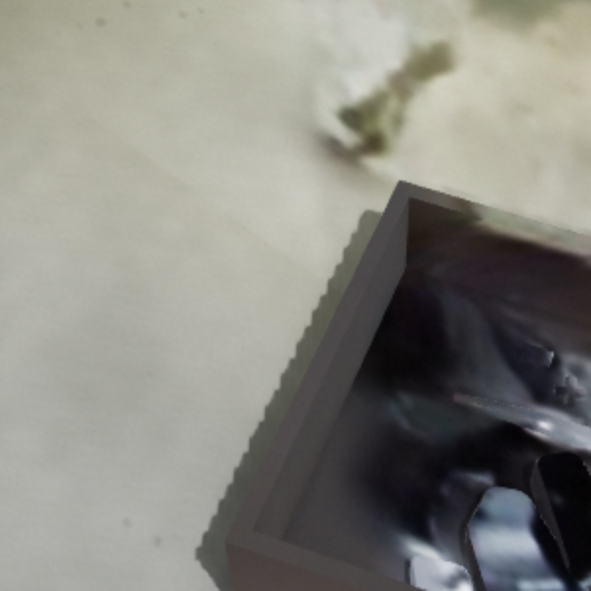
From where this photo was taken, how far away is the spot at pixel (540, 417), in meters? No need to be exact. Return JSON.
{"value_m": 0.95}
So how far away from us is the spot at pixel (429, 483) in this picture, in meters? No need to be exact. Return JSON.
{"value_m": 0.94}
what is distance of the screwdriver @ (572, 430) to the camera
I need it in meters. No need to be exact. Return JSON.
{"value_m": 0.94}
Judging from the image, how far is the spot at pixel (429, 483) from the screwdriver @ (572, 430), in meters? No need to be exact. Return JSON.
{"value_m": 0.10}
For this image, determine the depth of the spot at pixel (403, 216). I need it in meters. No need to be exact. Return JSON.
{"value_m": 0.97}
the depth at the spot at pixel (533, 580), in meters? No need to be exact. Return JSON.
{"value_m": 0.86}
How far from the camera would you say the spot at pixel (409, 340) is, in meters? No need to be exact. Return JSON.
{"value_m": 1.00}
